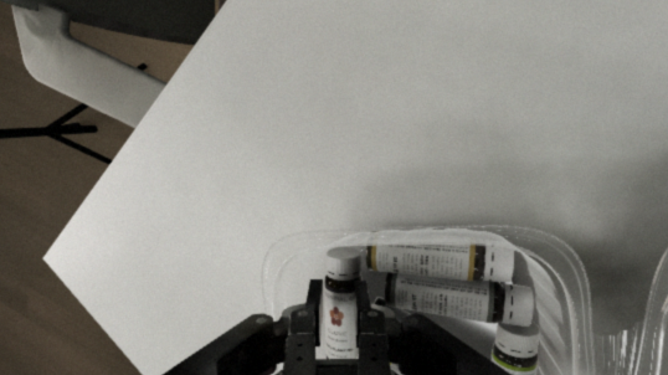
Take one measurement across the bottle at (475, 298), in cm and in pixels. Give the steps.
Real size ≈ 7.8 cm
Endpoints: (385, 284), (533, 308)
Size in the image = √((533 − 385)² + (308 − 284)²) = 150 px
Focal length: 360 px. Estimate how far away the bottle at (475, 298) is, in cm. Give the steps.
Distance = focal length × real size ÷ size in the image = 360 × 7.8 ÷ 150 = 18.7 cm
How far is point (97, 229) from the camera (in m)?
0.303
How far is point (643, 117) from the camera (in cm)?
17.2
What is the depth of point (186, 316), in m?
0.301
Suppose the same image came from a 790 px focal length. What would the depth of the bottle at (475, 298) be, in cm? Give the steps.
Distance = focal length × real size ÷ size in the image = 790 × 7.8 ÷ 150 = 41.1 cm
